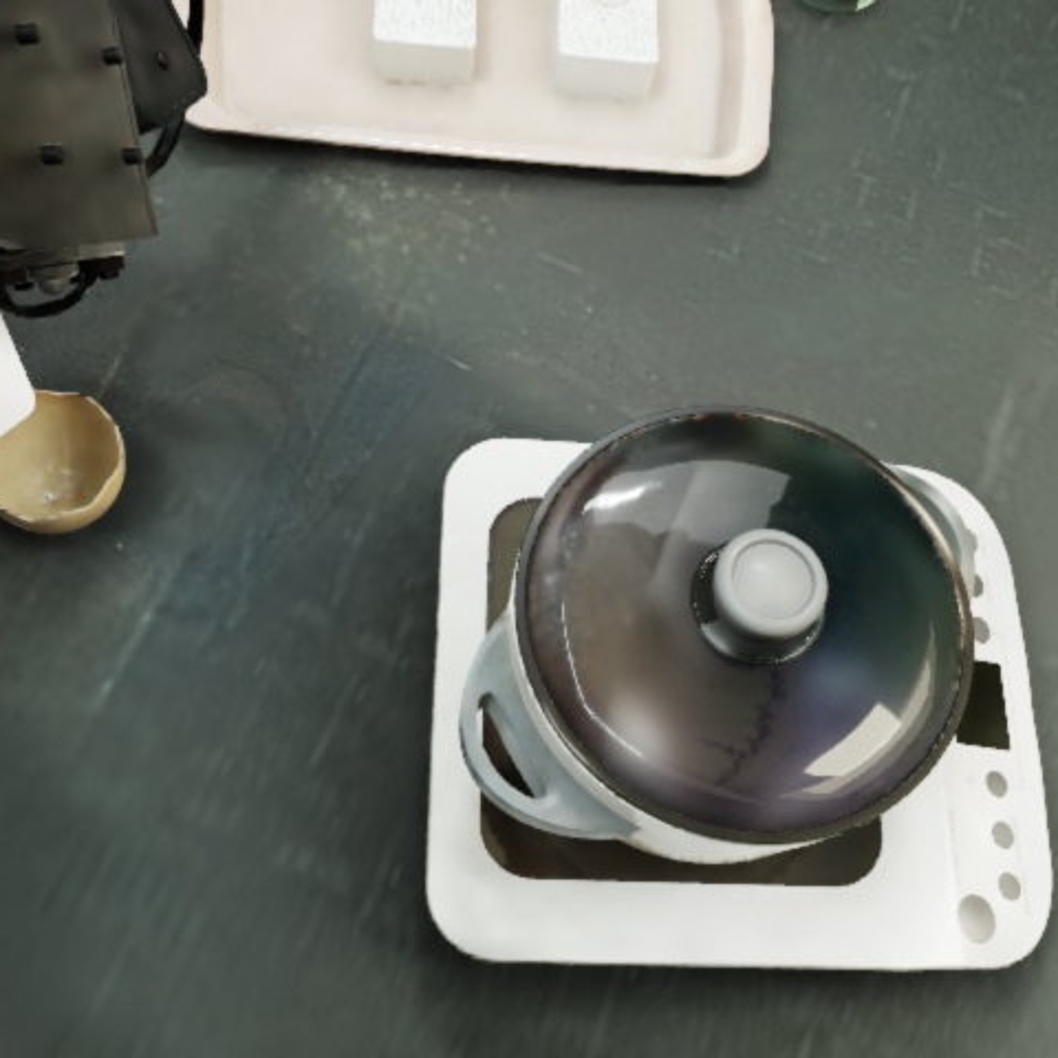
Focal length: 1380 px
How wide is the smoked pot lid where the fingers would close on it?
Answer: 0.115m
